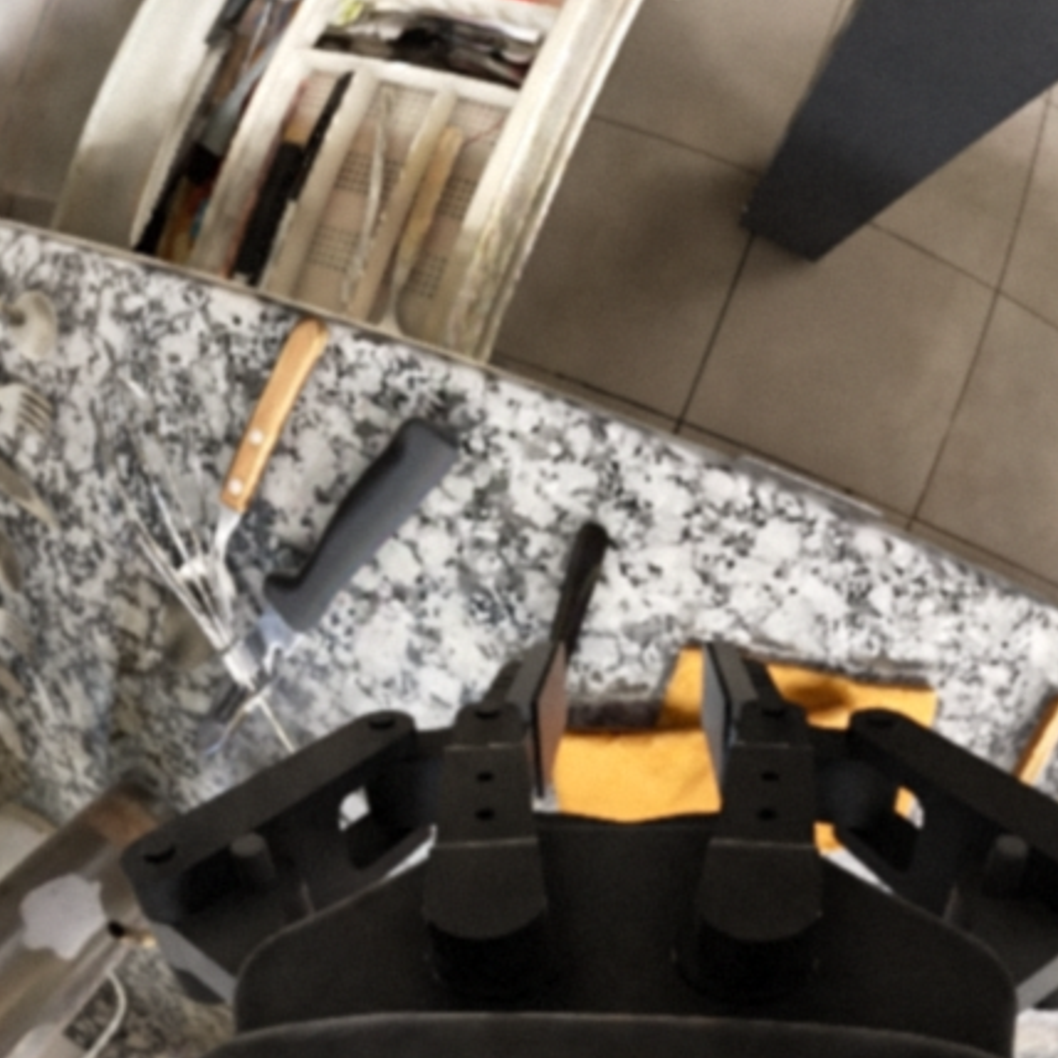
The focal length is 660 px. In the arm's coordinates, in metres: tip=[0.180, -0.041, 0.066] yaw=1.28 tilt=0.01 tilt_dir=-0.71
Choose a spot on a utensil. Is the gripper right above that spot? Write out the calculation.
Utensil: at (418, 218)
Spot straight below the gripper: (637, 568)
Offset right in the image: about -0.134 m
Offset up in the image: about 0.189 m
Image right, in the arm's axes = (cos(yaw), sin(yaw)) = (cos(1.28), sin(1.28)) = (0.287, 0.958)
Image up, in the arm's axes = (-sin(yaw), cos(yaw)) = (-0.958, 0.287)
Move = offset right * image right + offset up * image up = -0.134 * (0.287, 0.958) + 0.189 * (-0.958, 0.287) = (-0.220, -0.074) m
Goal = tip + move = (0.180, -0.041) + (-0.220, -0.074) = (-0.040, -0.115) m
Length of the move = sqrt((-0.220)^2 + (-0.074)^2) = 0.232 m
Lined up (within 0.02 m)? 0.232 >= 0.02, so no
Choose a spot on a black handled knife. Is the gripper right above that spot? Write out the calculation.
Black handled knife: at (290, 596)
Spot straight below the gripper: (637, 568)
Offset right in the image: about -0.142 m
Offset up in the image: about -0.007 m
Image right, in the arm's axes = (cos(yaw), sin(yaw)) = (cos(1.28), sin(1.28)) = (0.287, 0.958)
Image up, in the arm's axes = (-sin(yaw), cos(yaw)) = (-0.958, 0.287)
Move = offset right * image right + offset up * image up = -0.142 * (0.287, 0.958) + (-0.007) * (-0.958, 0.287) = (-0.034, -0.138) m
Goal = tip + move = (0.180, -0.041) + (-0.034, -0.138) = (0.146, -0.179) m
Length of the move = sqrt((-0.034)^2 + (-0.138)^2) = 0.142 m
Lined up (within 0.02 m)? 0.142 >= 0.02, so no
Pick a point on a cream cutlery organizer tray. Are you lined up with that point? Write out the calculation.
Cream cutlery organizer tray: at (307, 260)
Spot straight below the gripper: (637, 568)
Offset right in the image: about -0.219 m
Offset up in the image: about 0.174 m
Image right, in the arm's axes = (cos(yaw), sin(yaw)) = (cos(1.28), sin(1.28)) = (0.287, 0.958)
Image up, in the arm's axes = (-sin(yaw), cos(yaw)) = (-0.958, 0.287)
Move = offset right * image right + offset up * image up = -0.219 * (0.287, 0.958) + 0.174 * (-0.958, 0.287) = (-0.230, -0.160) m
Goal = tip + move = (0.180, -0.041) + (-0.230, -0.160) = (-0.050, -0.201) m
Length of the move = sqrt((-0.230)^2 + (-0.160)^2) = 0.280 m
Lined up (within 0.02 m)? 0.280 >= 0.02, so no
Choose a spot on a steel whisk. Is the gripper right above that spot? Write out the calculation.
Steel whisk: at (236, 653)
Spot straight below the gripper: (637, 568)
Offset right in the image: about -0.173 m
Offset up in the image: about -0.033 m
Image right, in the arm's axes = (cos(yaw), sin(yaw)) = (cos(1.28), sin(1.28)) = (0.287, 0.958)
Image up, in the arm's axes = (-sin(yaw), cos(yaw)) = (-0.958, 0.287)
Move = offset right * image right + offset up * image up = -0.173 * (0.287, 0.958) + (-0.033) * (-0.958, 0.287) = (-0.018, -0.175) m
Goal = tip + move = (0.180, -0.041) + (-0.018, -0.175) = (0.162, -0.216) m
Length of the move = sqrt((-0.018)^2 + (-0.175)^2) = 0.176 m
Lined up (within 0.02 m)? 0.176 >= 0.02, so no
